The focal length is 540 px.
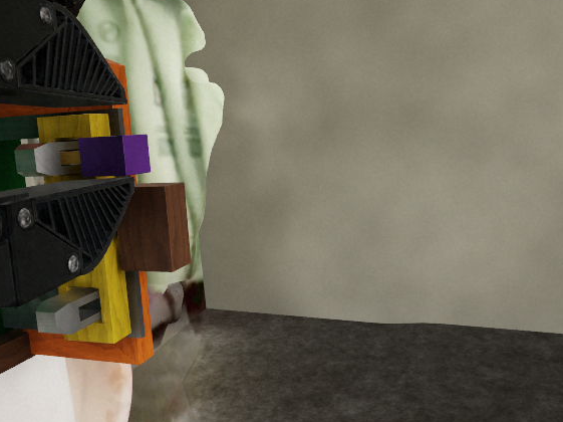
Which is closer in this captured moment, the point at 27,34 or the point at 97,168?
the point at 27,34

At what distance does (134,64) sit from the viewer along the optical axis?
1.064m

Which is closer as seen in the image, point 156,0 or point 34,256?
point 34,256

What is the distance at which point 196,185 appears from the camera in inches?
45.54

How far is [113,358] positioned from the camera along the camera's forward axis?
9.51 inches

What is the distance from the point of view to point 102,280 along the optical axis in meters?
0.218

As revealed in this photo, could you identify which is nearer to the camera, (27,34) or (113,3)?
(27,34)

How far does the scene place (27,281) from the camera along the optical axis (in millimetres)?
129

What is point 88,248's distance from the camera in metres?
0.158

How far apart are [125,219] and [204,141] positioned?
0.898m

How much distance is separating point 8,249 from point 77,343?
13.8 centimetres

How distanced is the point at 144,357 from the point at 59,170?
0.298ft

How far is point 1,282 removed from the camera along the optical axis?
4.75 inches

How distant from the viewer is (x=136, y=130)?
109.3cm

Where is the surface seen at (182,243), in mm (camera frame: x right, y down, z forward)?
(-40, 13, 220)

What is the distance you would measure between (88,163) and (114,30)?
3.205 feet

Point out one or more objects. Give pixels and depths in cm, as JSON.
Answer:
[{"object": "bead knife", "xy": [141, 231], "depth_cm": 21.5}, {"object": "wedge", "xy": [99, 163], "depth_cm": 19.3}]

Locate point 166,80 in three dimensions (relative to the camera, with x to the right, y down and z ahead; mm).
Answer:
(-228, -256, 1070)
